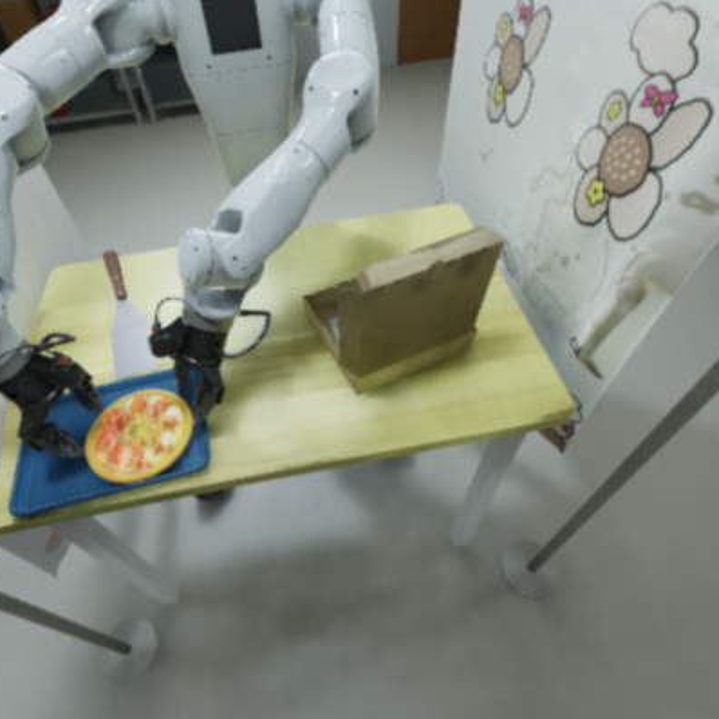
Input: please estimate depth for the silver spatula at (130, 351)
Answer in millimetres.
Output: 841 mm
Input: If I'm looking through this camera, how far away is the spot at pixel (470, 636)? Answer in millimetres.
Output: 1207 mm
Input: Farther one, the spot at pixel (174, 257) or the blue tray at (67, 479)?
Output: The spot at pixel (174, 257)
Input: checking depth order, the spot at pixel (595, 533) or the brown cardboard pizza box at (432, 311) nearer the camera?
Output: The brown cardboard pizza box at (432, 311)
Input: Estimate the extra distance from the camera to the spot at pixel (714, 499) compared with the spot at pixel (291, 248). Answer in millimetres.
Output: 411 mm
